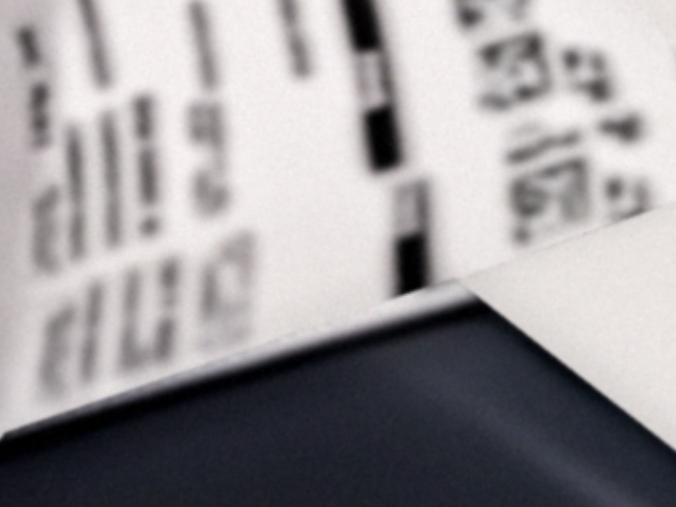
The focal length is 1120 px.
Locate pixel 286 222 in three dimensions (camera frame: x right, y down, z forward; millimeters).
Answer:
(-12, -7, 263)

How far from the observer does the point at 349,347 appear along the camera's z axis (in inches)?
9.29

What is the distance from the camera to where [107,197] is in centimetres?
27.7

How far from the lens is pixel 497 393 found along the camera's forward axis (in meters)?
0.225

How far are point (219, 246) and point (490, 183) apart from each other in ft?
0.214

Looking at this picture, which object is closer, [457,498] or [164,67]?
[457,498]

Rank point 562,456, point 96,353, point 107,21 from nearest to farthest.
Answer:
point 562,456 → point 96,353 → point 107,21

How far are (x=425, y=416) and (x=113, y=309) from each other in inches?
3.30

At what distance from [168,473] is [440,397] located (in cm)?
6.0

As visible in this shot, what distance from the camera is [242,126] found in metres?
0.272

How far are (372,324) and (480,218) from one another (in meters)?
0.037

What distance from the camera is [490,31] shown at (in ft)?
0.859

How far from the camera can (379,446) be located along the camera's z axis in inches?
9.01

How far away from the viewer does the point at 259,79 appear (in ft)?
0.900

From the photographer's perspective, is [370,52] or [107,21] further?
[107,21]

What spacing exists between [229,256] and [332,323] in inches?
1.49

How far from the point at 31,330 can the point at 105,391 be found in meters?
0.025

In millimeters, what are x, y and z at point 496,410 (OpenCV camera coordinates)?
(32, 32, 224)

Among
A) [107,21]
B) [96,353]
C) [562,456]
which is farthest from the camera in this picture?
[107,21]

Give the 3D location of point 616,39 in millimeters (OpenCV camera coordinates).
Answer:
(64, -49, 253)

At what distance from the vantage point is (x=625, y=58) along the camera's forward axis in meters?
0.251

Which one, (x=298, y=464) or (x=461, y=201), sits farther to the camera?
(x=461, y=201)

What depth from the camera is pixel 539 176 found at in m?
0.249
